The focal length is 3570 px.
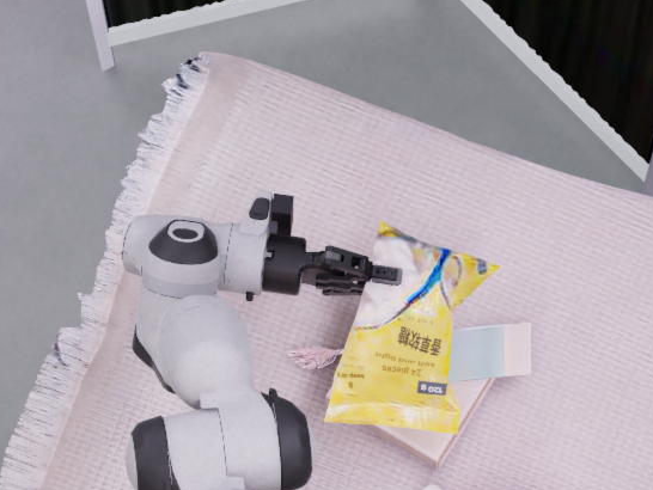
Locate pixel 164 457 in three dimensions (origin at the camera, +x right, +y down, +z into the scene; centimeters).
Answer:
(-18.5, 24.2, 406.5)

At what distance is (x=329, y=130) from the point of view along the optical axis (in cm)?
474.8

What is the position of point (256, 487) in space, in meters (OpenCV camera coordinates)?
(-0.080, 0.278, 4.092)

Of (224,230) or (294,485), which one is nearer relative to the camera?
(294,485)

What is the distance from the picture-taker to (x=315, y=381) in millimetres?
4643

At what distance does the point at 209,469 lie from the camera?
406.8cm

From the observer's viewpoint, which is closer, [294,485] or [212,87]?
[294,485]

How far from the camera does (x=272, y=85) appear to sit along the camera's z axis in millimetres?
4768

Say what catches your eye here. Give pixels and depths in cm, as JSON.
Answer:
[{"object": "yellow white snack bag", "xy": [412, 343], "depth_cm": 449.6}]

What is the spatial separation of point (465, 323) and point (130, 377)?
0.443 m

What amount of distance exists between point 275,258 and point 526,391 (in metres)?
0.392

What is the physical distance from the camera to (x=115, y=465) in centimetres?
461.4

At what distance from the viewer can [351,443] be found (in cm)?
461.7

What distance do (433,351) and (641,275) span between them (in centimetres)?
34.4

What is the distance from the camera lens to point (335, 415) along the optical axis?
14.744ft

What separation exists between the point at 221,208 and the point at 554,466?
1.830 ft

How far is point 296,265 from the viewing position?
4495 millimetres
